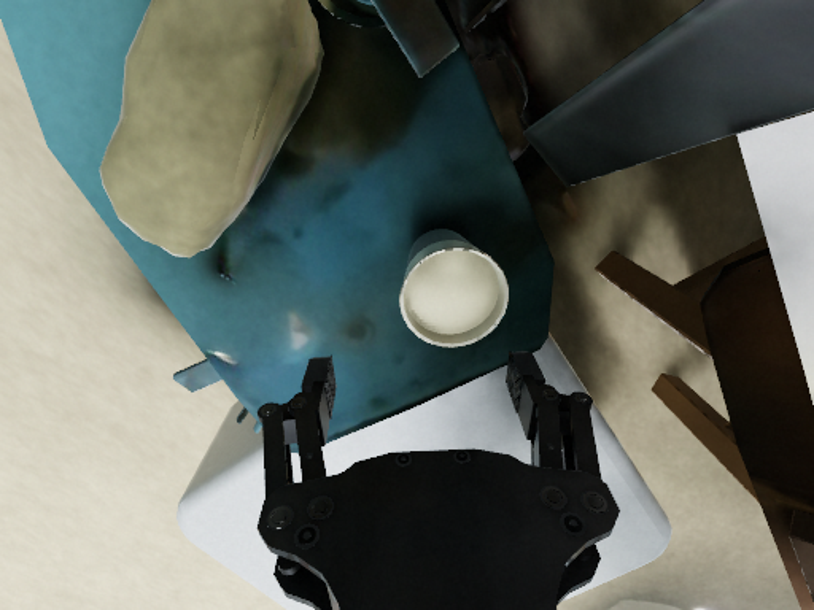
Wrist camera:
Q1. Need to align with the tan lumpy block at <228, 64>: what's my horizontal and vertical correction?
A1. 83 mm left and 105 mm up.

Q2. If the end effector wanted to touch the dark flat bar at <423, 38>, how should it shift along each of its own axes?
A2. 7 mm right, 115 mm up and 124 mm forward.

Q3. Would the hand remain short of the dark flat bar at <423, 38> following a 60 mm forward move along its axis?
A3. Yes.

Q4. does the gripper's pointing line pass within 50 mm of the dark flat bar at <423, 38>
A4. No.

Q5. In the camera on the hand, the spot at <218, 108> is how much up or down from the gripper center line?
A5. 87 mm up.

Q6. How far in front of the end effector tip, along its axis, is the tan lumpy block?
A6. 85 mm.

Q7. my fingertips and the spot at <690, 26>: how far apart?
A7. 152 mm.

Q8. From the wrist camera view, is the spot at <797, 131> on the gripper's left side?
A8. No.

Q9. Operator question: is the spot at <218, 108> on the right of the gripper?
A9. No.

